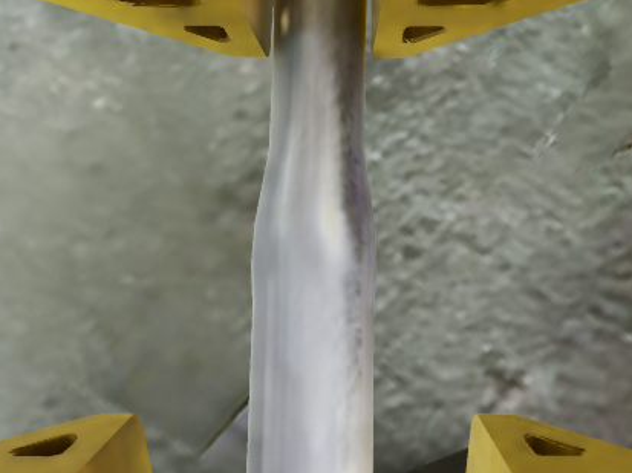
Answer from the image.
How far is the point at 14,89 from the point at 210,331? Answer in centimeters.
9.1 centimeters or so.
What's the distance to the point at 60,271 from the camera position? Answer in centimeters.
21.7 centimeters or so.
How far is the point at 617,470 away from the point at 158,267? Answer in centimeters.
The distance is about 15.9 centimeters.
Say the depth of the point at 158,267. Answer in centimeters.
The depth is 21.6 centimeters.
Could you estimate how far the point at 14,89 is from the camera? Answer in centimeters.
The camera is 23.5 centimeters from the point at 14,89.
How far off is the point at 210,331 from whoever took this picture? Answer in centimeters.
Looks like 20.9 centimeters.
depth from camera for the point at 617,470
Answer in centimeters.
I'd estimate 7.4 centimeters.
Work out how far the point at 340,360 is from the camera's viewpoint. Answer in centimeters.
Somewhere near 9.6 centimeters.
